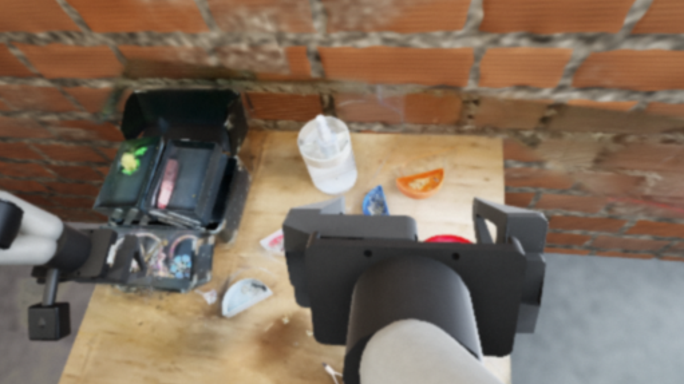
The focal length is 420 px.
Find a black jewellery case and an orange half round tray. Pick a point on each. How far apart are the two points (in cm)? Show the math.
Black jewellery case: at (134, 210), depth: about 78.2 cm
Orange half round tray: at (439, 175), depth: about 89.0 cm
Difference in the image plane: about 60.3 cm
Depth difference = 89.0 - 78.2 = 10.8 cm
Total distance = sqrt(difference in the image plane^2 + depth difference^2) = sqrt(60.3^2 + 10.8^2) = 61.3 cm
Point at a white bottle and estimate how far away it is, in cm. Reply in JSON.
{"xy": [331, 149], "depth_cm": 76.7}
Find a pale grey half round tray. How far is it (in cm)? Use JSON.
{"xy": [241, 300], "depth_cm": 82.8}
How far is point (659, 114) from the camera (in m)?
0.812
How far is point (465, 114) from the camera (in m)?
0.886
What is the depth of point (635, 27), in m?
0.650
